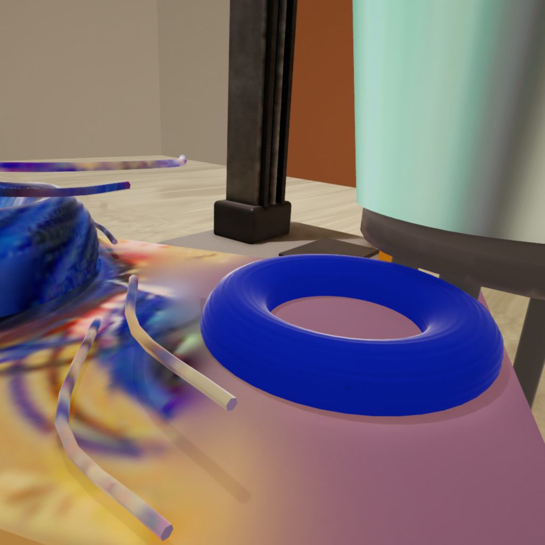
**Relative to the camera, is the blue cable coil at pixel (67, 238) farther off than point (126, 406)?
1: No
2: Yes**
2

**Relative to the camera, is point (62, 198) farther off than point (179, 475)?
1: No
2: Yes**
2

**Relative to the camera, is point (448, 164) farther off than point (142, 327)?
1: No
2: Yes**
2

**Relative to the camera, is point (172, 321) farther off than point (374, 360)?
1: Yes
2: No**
1

